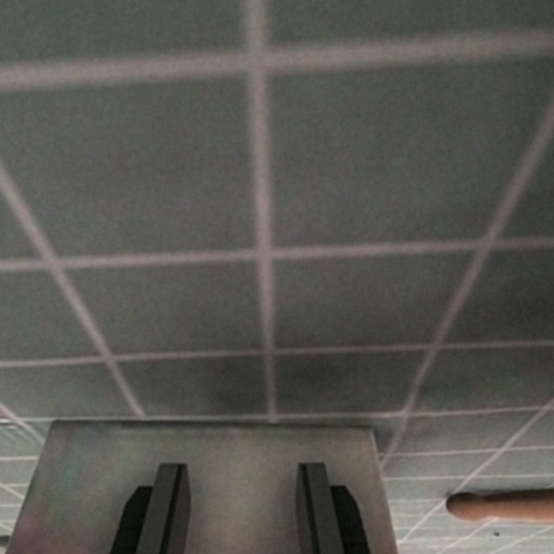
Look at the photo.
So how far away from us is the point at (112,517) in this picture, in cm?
approx. 12 centimeters
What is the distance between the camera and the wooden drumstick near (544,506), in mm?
approx. 206 millimeters
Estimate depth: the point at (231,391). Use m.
approx. 0.13 meters
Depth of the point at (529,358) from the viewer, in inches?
approx. 5 inches
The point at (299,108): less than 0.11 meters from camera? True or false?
true
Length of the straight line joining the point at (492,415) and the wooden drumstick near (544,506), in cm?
approx. 11 centimeters
